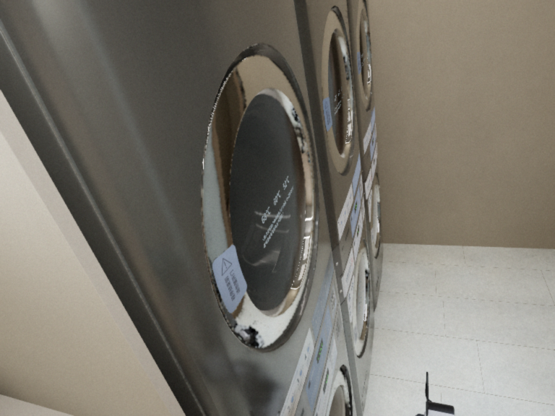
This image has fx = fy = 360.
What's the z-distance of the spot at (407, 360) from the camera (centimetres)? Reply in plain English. From the lens, the spot at (407, 360) is about 205.4 cm away.
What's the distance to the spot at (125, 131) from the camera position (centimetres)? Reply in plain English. The distance from the camera to the spot at (125, 131) is 34.4 cm.
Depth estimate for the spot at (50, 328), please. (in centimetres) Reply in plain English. The distance between the camera and the spot at (50, 328) comes out to 39.7 cm.
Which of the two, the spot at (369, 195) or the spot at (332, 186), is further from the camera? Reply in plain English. Between the spot at (369, 195) and the spot at (332, 186), the one lying at greater depth is the spot at (369, 195).
